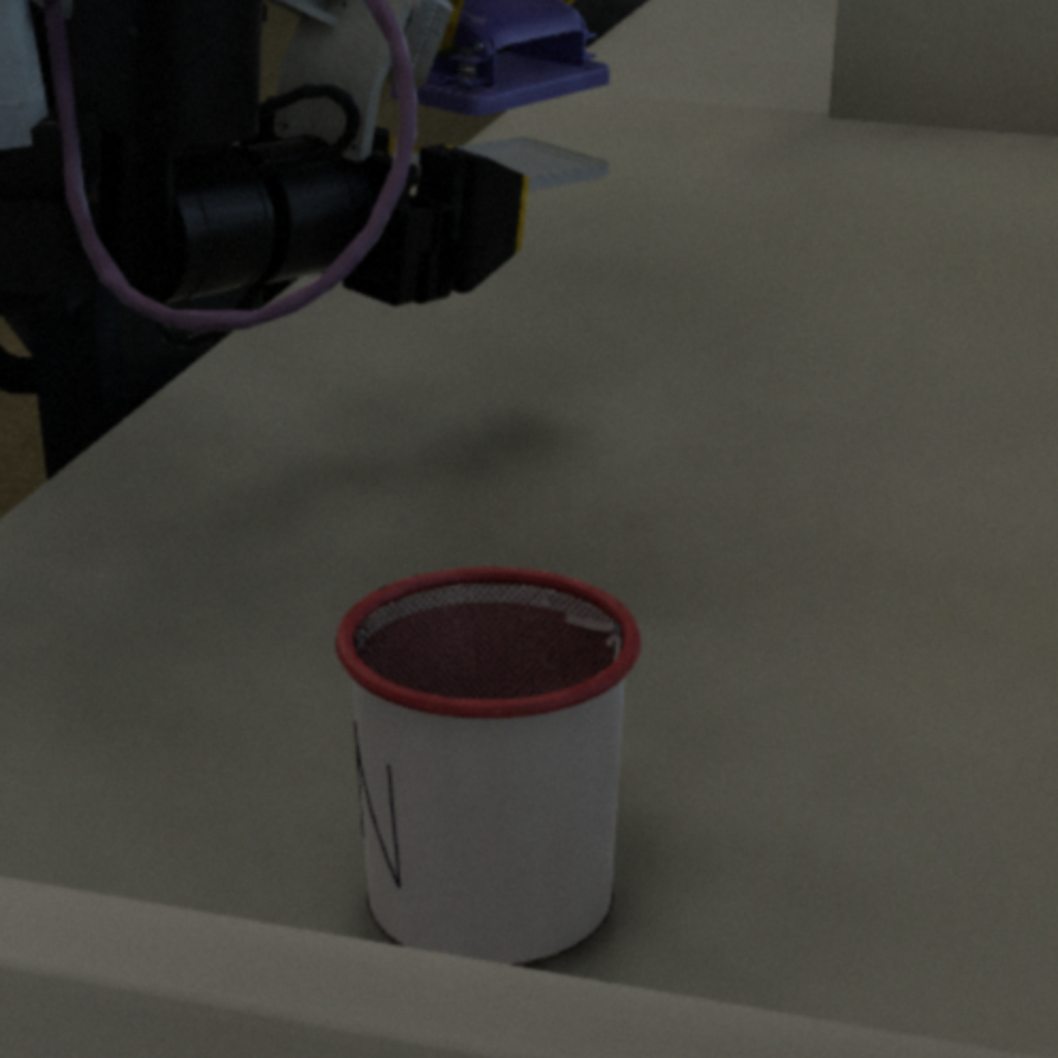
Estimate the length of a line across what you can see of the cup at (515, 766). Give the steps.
Real size ≈ 8.0 cm
Opposite edges: (357, 749), (617, 777)
Size in the image = √((617 - 357)² + (777 - 749)²) = 262 px
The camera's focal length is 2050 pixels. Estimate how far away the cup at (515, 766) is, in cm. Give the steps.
Distance = focal length × real size / size in the image = 2050 × 8.0 / 262 = 62.6 cm
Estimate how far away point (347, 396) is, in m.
1.06
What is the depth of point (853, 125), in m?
1.57
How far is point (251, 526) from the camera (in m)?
0.92
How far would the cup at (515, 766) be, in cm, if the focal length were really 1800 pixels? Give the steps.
Distance = focal length × real size / size in the image = 1800 × 8.0 / 262 = 55.0 cm
